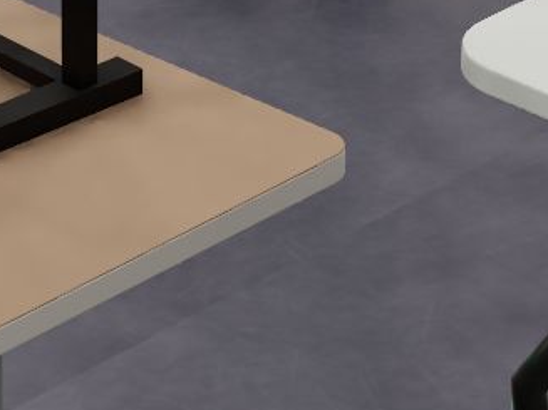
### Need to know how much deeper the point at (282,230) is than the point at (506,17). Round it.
1.6 m

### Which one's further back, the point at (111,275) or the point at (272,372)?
the point at (272,372)

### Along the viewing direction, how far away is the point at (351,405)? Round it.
6.0 m

